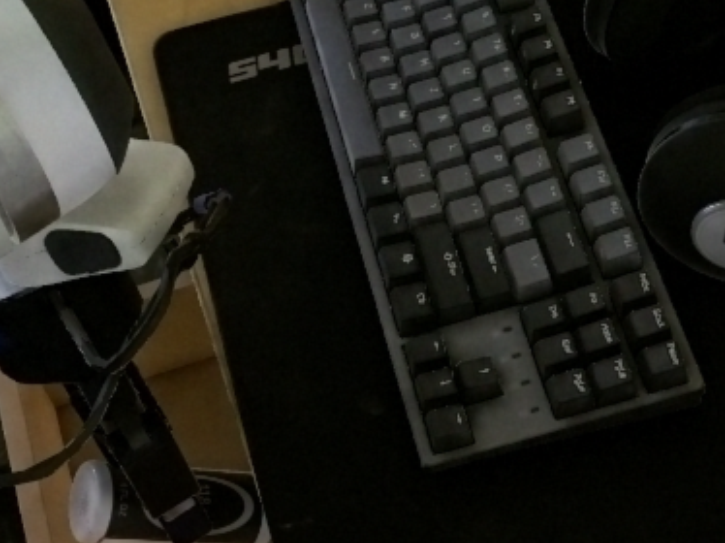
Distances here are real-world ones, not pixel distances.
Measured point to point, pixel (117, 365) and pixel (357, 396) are 170 millimeters apart.
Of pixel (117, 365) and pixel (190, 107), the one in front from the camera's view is pixel (117, 365).
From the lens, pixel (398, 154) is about 744 millimeters away.
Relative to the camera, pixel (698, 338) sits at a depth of 712 millimeters.
